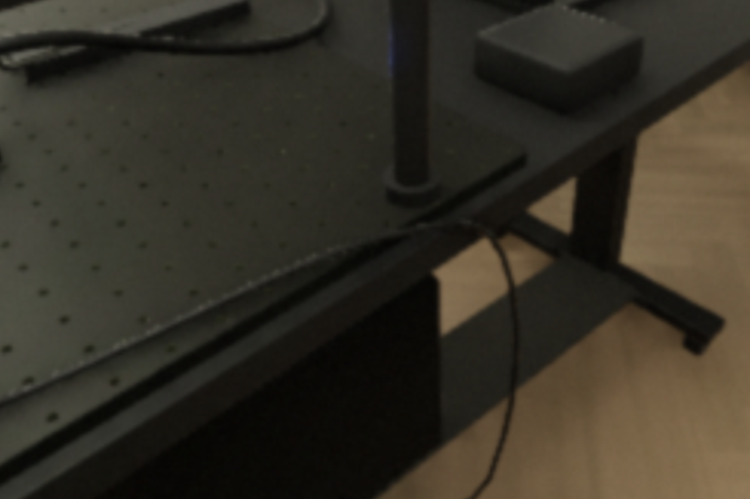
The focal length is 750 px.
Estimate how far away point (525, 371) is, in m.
1.254
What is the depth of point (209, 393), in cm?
39.3
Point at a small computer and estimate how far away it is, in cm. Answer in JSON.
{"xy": [573, 65], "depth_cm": 60.8}
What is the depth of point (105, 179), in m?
0.522
